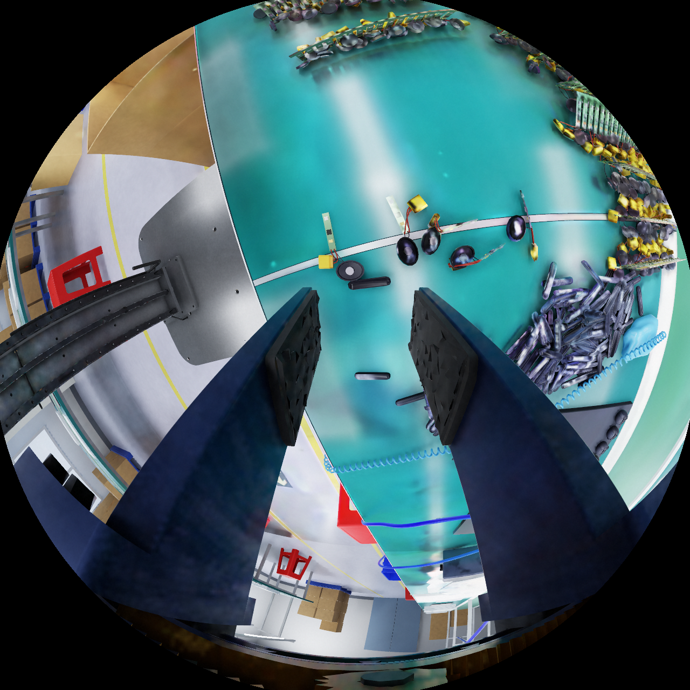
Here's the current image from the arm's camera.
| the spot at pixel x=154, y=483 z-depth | 0.7 inches |
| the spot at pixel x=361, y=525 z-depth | 33.9 inches |
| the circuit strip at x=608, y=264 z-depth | 4.0 inches |
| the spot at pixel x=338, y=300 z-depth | 6.6 inches |
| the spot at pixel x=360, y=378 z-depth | 7.5 inches |
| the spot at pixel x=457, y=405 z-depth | 1.8 inches |
